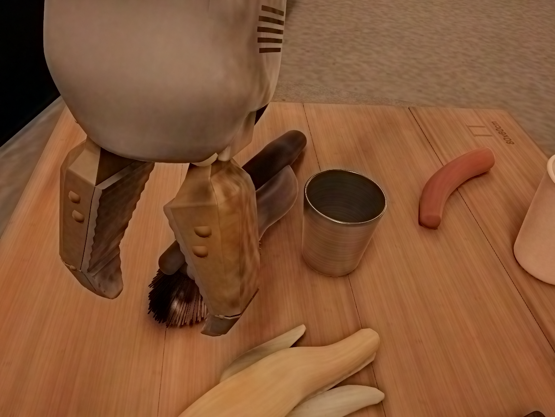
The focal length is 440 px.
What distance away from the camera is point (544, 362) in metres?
0.337

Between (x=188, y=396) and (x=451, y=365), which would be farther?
(x=451, y=365)

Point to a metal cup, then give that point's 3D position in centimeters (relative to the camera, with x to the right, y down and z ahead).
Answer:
(328, 234), at (3.9, 2.0, 33.7)

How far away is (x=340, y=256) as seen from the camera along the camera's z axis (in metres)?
0.355

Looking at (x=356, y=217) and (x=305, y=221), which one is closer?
(x=305, y=221)

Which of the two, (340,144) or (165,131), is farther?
(340,144)

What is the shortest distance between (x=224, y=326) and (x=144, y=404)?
0.119 m

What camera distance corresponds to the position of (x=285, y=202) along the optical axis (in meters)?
0.391

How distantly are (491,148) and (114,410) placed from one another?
0.504 metres

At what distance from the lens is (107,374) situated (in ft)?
0.986

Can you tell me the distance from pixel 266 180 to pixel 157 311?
0.471 feet

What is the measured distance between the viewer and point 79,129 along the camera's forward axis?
0.504 meters

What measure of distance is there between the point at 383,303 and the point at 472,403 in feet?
0.310

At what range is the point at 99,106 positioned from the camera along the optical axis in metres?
0.152

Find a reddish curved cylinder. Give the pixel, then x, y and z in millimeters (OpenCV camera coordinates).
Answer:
(467, 161), at (207, -51, 479)

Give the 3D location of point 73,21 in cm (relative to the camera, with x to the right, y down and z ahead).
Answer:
(-6.7, -6.1, 14.3)

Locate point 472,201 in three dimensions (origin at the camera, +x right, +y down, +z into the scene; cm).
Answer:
(21.0, -0.8, 47.2)

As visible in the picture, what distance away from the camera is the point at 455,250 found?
41.5 centimetres

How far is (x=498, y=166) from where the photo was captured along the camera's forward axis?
52.3cm
